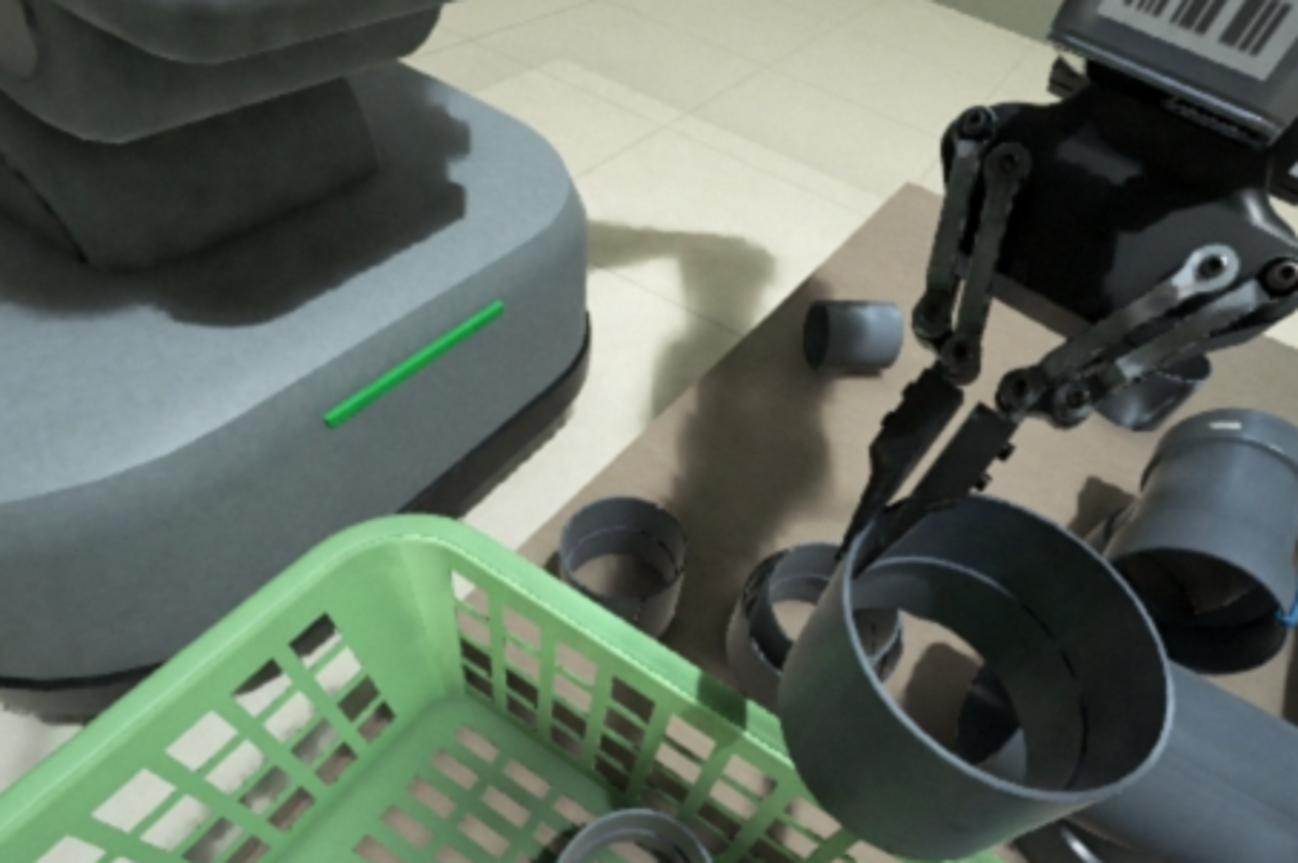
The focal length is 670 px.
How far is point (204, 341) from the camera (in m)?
0.37
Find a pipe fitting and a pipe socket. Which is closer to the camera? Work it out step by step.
Pipe fitting: pixel (1207, 490), depth ≈ 43.5 cm
Pipe socket: pixel (1013, 555), depth ≈ 22.2 cm
Comparison: 22.2 < 43.5
Closer to the camera: pipe socket
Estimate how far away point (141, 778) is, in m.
0.46
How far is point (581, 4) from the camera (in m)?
1.48
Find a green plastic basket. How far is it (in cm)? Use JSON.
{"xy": [407, 635], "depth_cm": 32.6}
